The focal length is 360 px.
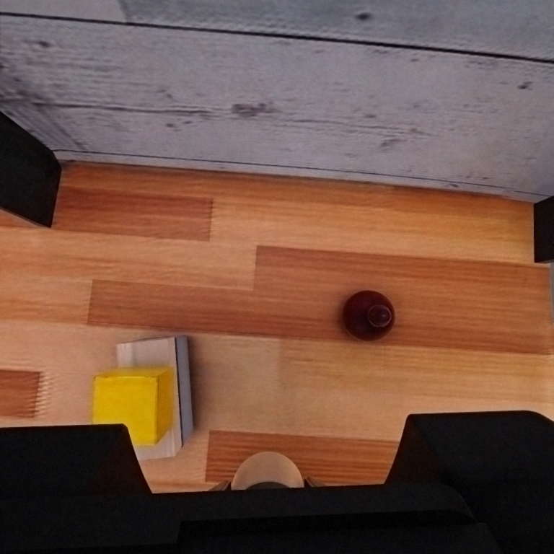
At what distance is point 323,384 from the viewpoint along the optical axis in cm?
23.0

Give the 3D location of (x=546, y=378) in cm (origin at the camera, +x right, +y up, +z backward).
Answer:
(17.8, -6.7, -23.5)

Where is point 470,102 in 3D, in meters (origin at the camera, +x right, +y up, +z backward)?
(0.083, 0.075, -0.152)

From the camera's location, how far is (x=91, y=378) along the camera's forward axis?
22.6 cm

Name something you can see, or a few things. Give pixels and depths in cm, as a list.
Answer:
- yellow block (135,405): 15.6 cm
- dark red wooden bulb (377,316): 19.5 cm
- blue block (185,412): 20.6 cm

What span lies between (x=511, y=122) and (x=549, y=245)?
108mm

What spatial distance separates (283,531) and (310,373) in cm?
20.1

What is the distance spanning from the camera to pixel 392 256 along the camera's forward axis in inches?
9.49

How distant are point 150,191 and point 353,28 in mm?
167

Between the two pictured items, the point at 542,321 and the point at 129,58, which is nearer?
the point at 129,58

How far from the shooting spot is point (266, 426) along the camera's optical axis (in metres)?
0.226

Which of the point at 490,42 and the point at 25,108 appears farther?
the point at 25,108

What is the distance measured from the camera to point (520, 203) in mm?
248

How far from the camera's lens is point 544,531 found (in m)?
0.043

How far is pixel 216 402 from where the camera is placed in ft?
0.744

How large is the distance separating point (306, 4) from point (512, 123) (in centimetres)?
11.3

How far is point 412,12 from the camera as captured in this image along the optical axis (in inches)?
4.38

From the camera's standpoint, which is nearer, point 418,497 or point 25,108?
point 418,497
